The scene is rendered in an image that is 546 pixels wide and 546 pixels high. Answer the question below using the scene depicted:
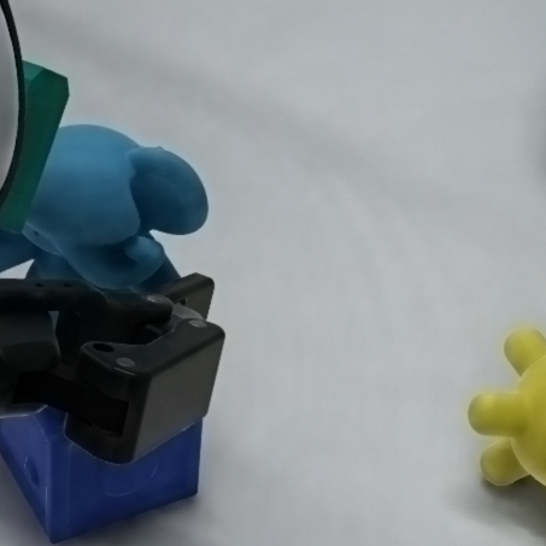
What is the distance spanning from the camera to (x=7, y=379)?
677 millimetres

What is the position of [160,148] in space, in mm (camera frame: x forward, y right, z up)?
(744, -33, 36)

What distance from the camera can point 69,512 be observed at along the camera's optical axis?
0.827 metres

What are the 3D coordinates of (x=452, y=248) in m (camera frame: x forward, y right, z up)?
(0.942, 0.066, 0.009)

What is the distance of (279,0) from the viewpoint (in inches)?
40.73

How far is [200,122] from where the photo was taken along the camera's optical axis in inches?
38.64

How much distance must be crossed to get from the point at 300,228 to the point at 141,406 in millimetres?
275

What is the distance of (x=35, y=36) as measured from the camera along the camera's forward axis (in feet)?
3.313

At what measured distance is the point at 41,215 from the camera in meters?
0.746

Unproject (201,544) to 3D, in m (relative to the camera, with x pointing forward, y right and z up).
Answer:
(0.839, -0.023, -0.089)

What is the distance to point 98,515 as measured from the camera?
0.836m

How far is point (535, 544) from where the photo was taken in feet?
2.784

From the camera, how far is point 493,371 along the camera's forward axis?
90.1 cm
